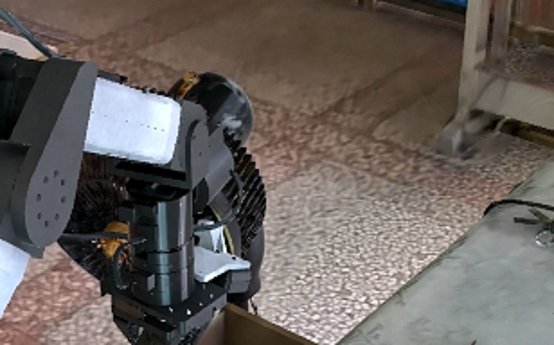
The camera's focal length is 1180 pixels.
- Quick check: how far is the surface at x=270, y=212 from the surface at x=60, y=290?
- 0.60 m
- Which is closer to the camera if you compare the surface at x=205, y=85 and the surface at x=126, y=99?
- the surface at x=126, y=99
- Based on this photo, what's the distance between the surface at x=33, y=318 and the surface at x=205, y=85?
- 1.36 m
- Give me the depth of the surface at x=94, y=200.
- 1.34 m
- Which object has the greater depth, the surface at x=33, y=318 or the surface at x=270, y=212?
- the surface at x=270, y=212
